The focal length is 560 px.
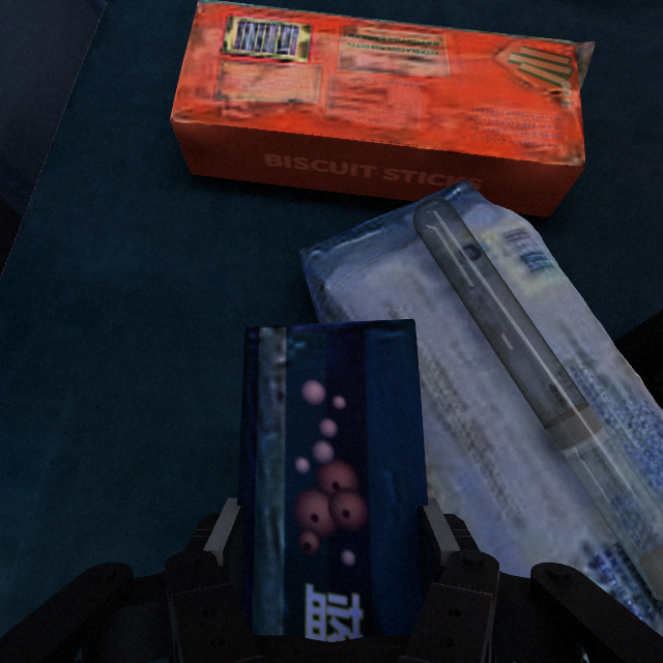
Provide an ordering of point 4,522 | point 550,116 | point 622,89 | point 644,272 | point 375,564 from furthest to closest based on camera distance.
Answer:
point 622,89
point 644,272
point 550,116
point 4,522
point 375,564

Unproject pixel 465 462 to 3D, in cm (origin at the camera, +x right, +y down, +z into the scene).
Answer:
(5.6, 5.5, 23.3)

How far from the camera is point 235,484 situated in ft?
0.93

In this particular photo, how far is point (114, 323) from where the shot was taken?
12.29 inches

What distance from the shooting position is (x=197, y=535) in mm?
157

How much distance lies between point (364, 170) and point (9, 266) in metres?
0.21

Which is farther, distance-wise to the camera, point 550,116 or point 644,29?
point 644,29

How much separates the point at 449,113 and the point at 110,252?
207 millimetres

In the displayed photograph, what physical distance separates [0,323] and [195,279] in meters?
0.11

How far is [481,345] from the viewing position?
9.81 inches

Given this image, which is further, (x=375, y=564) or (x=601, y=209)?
(x=601, y=209)

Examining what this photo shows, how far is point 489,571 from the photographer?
0.421 ft

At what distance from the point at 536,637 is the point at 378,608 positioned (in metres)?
0.05

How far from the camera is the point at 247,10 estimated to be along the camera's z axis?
322mm

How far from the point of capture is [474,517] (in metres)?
0.23

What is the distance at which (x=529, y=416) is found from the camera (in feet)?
0.78

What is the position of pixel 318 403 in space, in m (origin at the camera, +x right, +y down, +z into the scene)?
(-0.004, 0.023, 0.178)

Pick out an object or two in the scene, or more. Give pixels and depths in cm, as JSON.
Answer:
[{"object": "clear test tube", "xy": [493, 296], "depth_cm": 23.5}, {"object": "orange box", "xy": [425, 96], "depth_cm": 30.3}]
